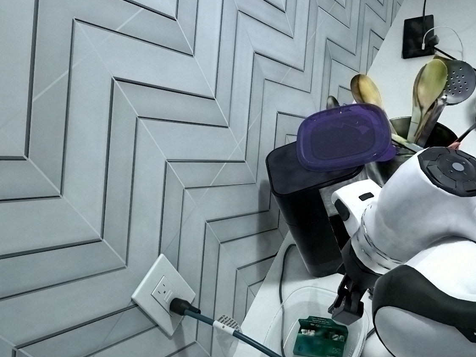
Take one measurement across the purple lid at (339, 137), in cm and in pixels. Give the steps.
Actual size ≈ 17.0 cm
Edge pixels: (296, 146), (390, 128)
Size in the image = √((390 − 296)² + (146 − 128)²) = 96 px
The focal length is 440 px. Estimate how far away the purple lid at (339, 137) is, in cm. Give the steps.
Depth = focal length × actual size / size in the image = 440 × 17.0 / 96 = 77.9 cm
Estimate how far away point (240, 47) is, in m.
0.80
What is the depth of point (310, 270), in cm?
89.5
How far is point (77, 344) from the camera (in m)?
0.55
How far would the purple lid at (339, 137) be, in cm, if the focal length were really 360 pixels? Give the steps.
Depth = focal length × actual size / size in the image = 360 × 17.0 / 96 = 63.8 cm
